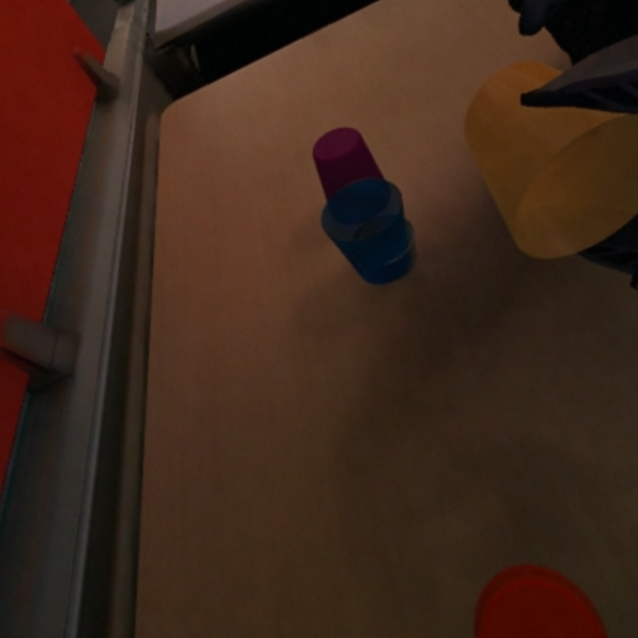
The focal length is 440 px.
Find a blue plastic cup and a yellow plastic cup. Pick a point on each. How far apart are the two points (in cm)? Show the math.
Blue plastic cup: pixel (387, 246), depth ~ 39.7 cm
Yellow plastic cup: pixel (611, 161), depth ~ 23.1 cm
Difference in the image plane ~ 10.8 cm
Depth difference = 39.7 - 23.1 = 16.6 cm
Straight-line distance = sqrt(difference in the image plane**2 + depth difference**2) = sqrt(10.8**2 + 16.6**2) = 19.8 cm
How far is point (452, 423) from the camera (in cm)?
35.6
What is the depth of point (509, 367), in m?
0.366
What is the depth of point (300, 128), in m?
0.658
